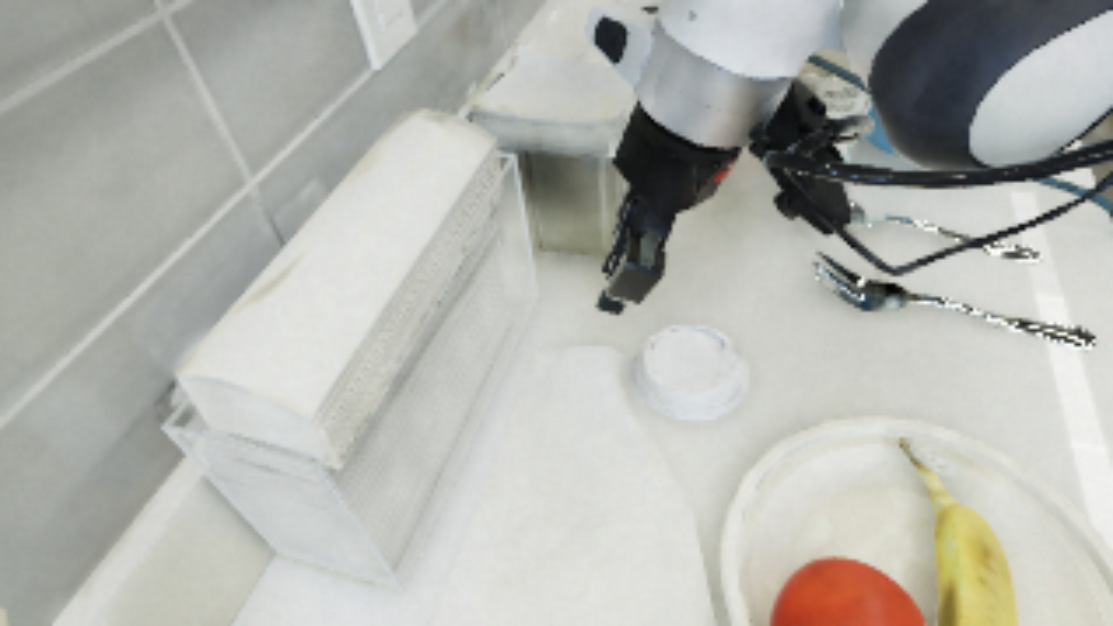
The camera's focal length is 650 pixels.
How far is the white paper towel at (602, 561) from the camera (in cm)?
42.1
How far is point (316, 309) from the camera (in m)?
0.323
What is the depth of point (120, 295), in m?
0.326
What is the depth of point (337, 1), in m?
0.446
